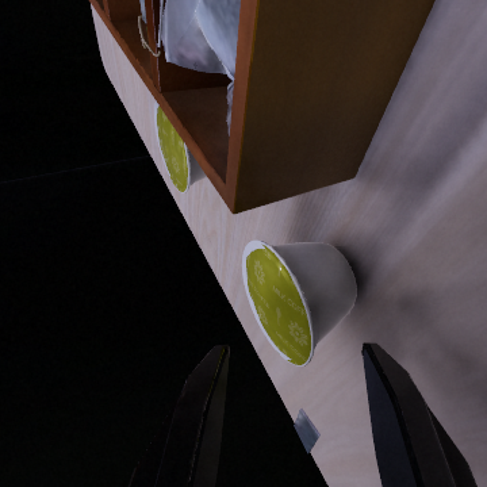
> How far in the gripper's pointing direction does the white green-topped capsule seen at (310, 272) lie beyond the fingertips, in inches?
~0.7 inches.
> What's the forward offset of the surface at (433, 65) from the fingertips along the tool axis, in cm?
~2.2 centimeters.
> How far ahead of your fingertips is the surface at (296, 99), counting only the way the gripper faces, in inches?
~0.3 inches.
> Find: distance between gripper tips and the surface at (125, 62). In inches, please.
~14.9 inches.
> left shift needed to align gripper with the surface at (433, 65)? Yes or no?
No.
